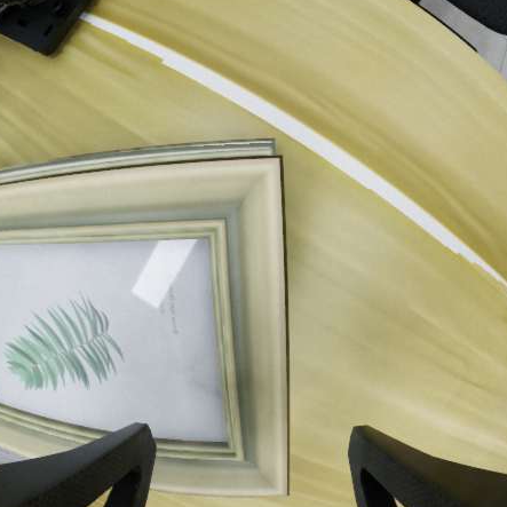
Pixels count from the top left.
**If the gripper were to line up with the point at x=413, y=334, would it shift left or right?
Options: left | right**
right

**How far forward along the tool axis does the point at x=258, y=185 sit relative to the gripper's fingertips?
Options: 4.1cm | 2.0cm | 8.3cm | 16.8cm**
2.0cm

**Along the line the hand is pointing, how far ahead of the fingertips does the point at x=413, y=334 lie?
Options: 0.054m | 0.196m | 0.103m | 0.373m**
0.103m

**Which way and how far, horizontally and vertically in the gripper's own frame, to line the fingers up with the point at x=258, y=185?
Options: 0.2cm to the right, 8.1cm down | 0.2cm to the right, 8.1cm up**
0.2cm to the right, 8.1cm up

